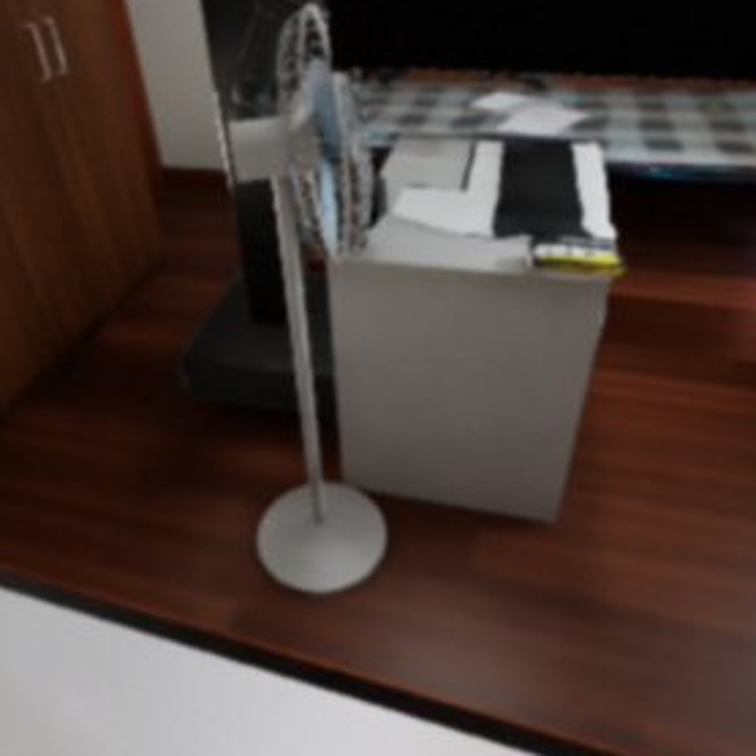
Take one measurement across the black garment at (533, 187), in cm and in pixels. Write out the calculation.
True size ~ 19.9 cm
Opposite edges: (497, 187), (578, 187)
Size in the image = 578 - 497 = 81 px
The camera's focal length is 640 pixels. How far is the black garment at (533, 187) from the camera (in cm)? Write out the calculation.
Distance = focal length * true size / size in the image = 640 * 19.9 / 81 = 157.2 cm
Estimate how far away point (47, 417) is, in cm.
216.4
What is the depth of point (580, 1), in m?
0.510
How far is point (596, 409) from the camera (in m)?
2.018
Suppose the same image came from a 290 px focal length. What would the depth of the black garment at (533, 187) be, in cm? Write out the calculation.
Distance = focal length * true size / size in the image = 290 * 19.9 / 81 = 71.2 cm
